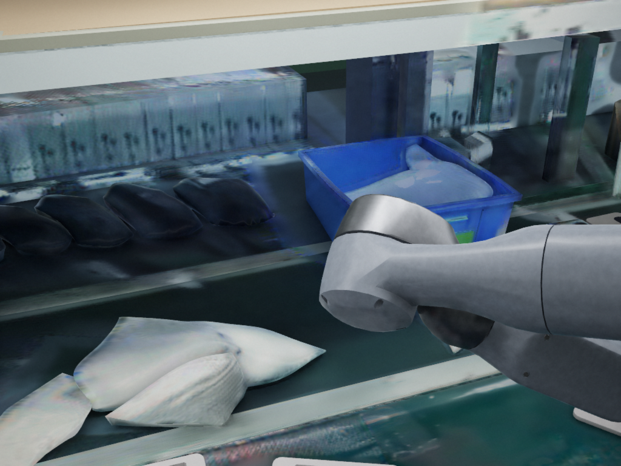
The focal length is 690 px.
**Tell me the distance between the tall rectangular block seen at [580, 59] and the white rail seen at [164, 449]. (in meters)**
1.21 m

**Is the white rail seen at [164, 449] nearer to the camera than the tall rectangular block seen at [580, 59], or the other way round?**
The white rail

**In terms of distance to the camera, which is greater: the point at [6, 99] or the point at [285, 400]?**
The point at [6, 99]

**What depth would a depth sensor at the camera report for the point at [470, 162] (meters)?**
1.42 m

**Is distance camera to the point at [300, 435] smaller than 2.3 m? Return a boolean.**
True

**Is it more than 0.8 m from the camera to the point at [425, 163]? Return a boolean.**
True

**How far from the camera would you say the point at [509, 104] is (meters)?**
1.96 m

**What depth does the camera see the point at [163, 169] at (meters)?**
1.73 m

